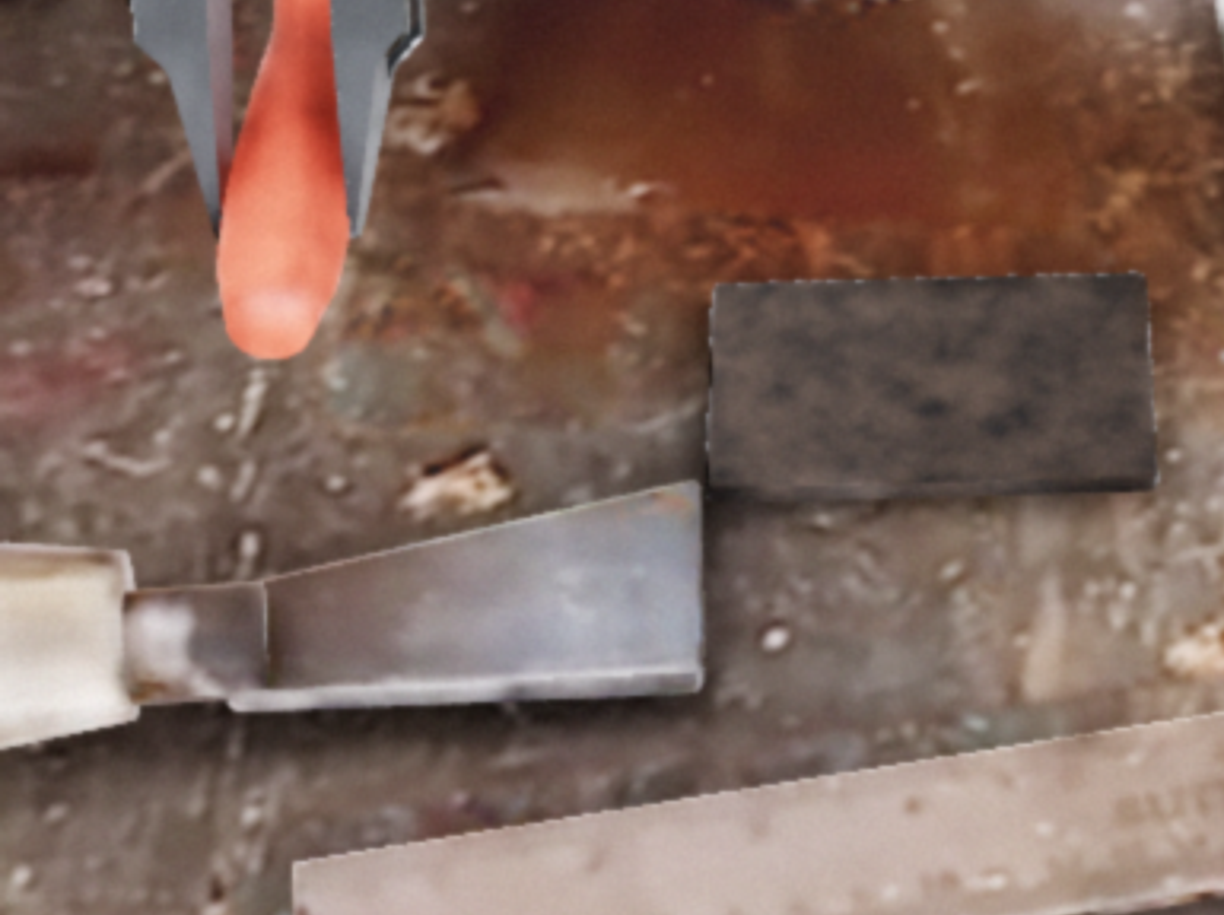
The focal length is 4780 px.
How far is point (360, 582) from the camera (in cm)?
83.6
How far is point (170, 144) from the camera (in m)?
0.937
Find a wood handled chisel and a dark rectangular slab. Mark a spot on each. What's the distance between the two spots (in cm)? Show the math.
Wood handled chisel: at (370, 621), depth ≈ 83.1 cm
Dark rectangular slab: at (869, 366), depth ≈ 88.5 cm
Offset in the image plane ≈ 9.5 cm
Depth offset = 88.5 - 83.1 = 5.4 cm
Distance = √(offset in the image plane² + depth offset²) = √(9.5² + 5.4²) = 10.9 cm
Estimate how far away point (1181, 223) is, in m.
0.917
